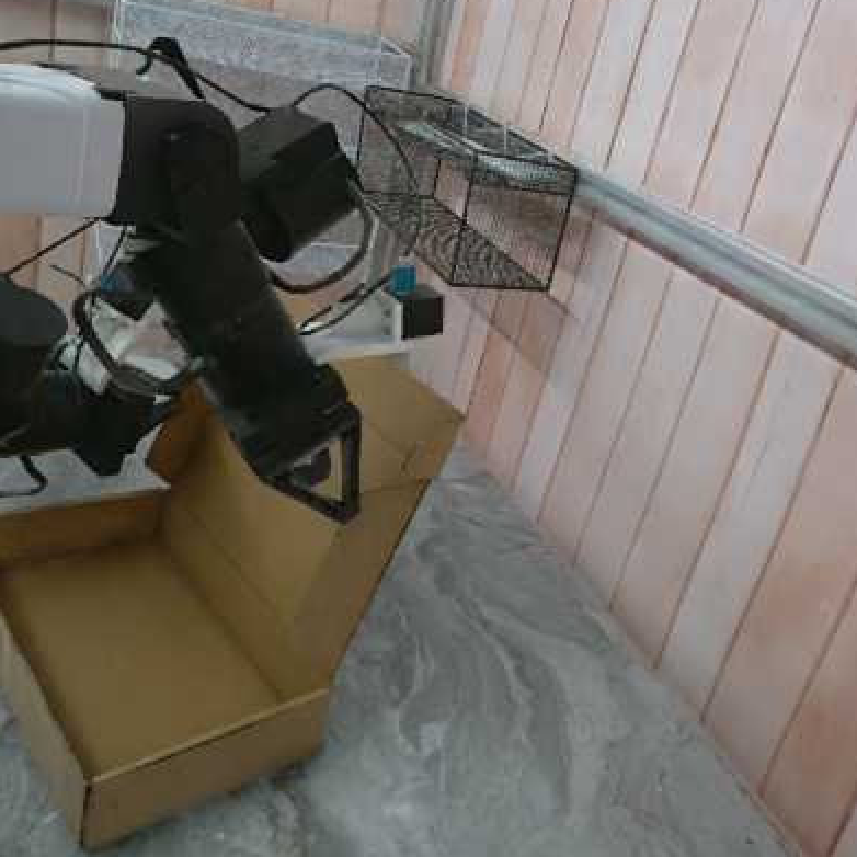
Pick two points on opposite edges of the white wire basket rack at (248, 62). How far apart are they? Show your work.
Actual span ≈ 33.2 cm
Edges: (114, 28), (405, 88)
Span in the image = sqrt((405 - 114)^2 + (88 - 28)^2) = 297 px
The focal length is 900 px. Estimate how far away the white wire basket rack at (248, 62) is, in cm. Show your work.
Distance = focal length * actual span / span in the image = 900 * 33.2 / 297 = 100.6 cm
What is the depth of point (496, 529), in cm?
93.8
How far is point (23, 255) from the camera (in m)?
1.123
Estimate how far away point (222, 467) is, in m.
0.755
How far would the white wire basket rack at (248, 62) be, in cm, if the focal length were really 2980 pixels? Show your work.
Distance = focal length * actual span / span in the image = 2980 * 33.2 / 297 = 333.1 cm
